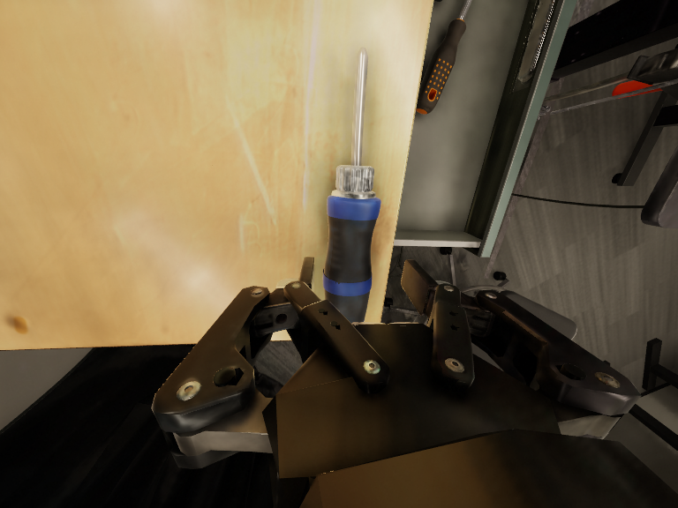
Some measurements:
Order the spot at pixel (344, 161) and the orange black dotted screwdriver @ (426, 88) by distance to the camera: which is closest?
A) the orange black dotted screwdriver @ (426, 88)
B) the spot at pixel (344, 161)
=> B)
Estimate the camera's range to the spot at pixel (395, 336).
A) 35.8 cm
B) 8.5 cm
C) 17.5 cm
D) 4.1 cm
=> B)
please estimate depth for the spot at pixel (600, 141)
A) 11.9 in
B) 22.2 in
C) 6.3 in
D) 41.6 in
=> D)
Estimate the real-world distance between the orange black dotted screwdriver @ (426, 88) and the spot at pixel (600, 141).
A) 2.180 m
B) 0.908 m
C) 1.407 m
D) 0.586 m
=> C)
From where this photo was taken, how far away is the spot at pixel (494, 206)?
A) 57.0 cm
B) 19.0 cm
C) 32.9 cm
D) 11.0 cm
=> C)
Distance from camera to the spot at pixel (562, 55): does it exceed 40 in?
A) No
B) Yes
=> A)
